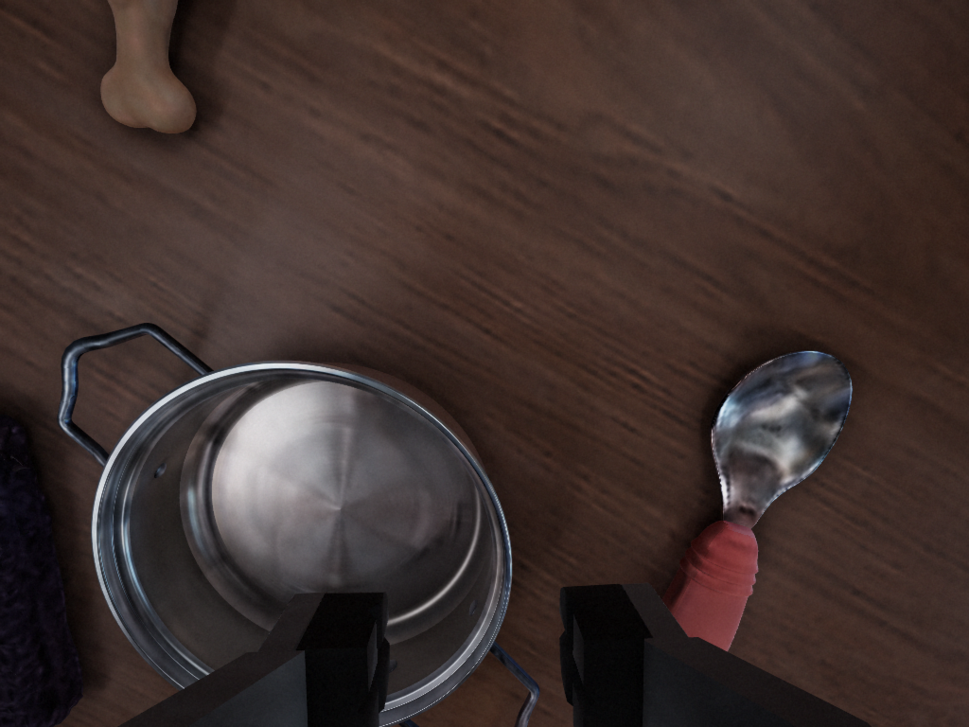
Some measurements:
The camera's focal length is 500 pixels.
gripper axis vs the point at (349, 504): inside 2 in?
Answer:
Yes
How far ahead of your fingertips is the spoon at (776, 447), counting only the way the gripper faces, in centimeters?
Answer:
I'd say 5.1 cm.
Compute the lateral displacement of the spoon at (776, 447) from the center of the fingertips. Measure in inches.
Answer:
That's 3.3 in right.
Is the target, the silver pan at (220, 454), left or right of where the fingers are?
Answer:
It's left for the silver pan at (220, 454).
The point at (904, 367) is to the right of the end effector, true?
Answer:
Yes
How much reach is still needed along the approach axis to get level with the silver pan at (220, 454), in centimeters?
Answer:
About 6.3 cm along the axis.
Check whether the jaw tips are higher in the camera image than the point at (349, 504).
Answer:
No.
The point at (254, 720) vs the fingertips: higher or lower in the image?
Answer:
The point at (254, 720) is lower in the image.
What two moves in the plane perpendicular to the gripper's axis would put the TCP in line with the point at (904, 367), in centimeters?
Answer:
It's 11.7 cm right and 4.0 cm up in the gripper's frame.
